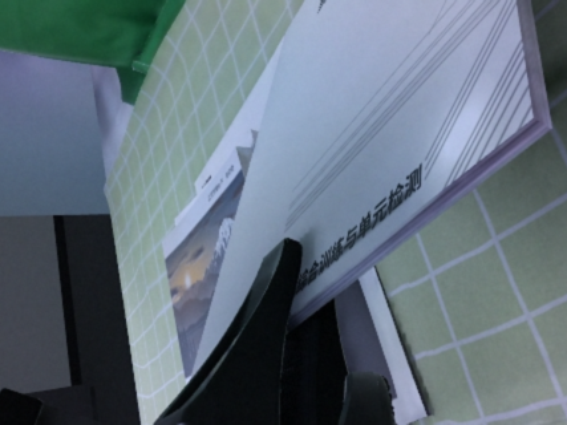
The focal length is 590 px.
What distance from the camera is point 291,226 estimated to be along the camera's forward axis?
0.736ft

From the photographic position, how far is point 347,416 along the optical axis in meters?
0.093

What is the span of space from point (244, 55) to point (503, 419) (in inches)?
14.00

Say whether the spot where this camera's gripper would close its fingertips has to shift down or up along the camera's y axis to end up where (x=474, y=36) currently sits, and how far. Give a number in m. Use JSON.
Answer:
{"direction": "up", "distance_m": 0.083}

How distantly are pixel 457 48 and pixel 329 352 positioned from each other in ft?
0.312

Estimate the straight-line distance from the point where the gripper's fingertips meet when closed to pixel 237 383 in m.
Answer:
0.069

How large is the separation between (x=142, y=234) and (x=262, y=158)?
1.551 ft

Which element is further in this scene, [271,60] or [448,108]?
[271,60]

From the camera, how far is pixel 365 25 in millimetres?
243

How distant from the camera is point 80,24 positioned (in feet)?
2.081

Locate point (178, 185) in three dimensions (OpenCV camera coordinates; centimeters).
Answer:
(-11.6, -3.0, 65.2)

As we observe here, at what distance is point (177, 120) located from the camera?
0.652m

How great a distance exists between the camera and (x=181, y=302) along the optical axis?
547mm

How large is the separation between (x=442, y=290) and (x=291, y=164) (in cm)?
11.7

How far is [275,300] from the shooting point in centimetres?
18.2

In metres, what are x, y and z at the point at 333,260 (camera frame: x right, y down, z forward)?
(0.015, 0.014, 0.171)

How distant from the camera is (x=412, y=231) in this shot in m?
0.142

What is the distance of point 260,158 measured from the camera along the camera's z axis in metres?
0.333

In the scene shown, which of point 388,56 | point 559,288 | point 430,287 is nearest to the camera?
point 388,56

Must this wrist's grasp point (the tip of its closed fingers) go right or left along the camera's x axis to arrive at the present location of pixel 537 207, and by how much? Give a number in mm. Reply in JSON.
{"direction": "right", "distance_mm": 72}

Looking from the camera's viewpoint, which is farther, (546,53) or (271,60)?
(271,60)

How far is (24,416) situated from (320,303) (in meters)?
0.085

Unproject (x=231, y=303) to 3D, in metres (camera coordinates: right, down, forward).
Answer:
(-0.023, 0.040, 0.261)

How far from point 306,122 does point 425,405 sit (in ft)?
0.569

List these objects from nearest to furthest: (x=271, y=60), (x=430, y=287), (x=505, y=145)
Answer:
(x=505, y=145) < (x=430, y=287) < (x=271, y=60)

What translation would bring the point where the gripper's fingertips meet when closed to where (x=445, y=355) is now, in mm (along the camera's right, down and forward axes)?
(44, 37, 200)

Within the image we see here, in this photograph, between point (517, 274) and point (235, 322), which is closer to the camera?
point (235, 322)
